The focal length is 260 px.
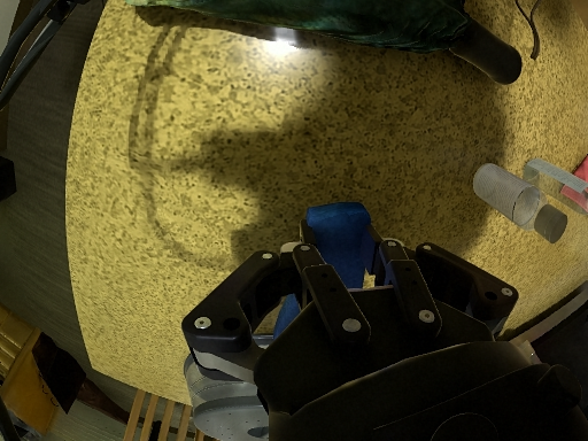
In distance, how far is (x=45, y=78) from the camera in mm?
731

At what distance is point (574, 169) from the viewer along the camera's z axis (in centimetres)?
19.7

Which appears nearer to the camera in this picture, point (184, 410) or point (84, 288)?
point (84, 288)

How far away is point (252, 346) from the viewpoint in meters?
0.08

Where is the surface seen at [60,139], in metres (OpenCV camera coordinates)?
(-1.173, -0.406, 0.893)

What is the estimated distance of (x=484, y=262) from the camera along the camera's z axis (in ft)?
0.82

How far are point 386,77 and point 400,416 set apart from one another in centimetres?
19.2

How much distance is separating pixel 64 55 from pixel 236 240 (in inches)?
54.40

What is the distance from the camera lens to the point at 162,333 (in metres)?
0.27

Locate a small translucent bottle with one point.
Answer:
(516, 207)

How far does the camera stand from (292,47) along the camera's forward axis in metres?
0.15

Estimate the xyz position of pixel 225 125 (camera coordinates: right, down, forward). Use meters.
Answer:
(-0.048, -0.067, 0.171)

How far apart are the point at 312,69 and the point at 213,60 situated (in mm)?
68

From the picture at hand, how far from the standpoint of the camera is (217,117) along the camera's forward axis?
16.8cm

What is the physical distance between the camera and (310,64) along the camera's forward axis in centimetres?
15.4

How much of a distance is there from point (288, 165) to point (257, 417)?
0.865 ft

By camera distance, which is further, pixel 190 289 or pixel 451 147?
pixel 190 289

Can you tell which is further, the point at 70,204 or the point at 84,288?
the point at 84,288
